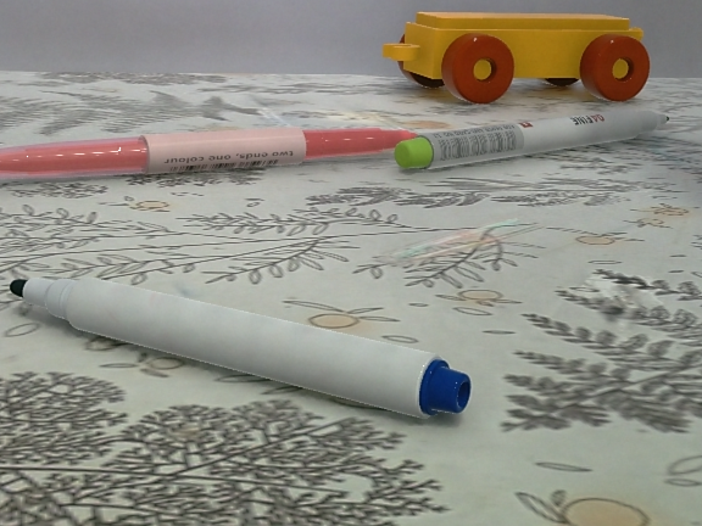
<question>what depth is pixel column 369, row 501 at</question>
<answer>0.151 m</answer>
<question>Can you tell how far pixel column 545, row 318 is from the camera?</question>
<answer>0.224 m</answer>
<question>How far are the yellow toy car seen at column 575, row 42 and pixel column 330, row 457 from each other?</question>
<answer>0.377 m</answer>
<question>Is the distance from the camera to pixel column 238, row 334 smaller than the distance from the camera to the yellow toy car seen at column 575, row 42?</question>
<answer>yes</answer>
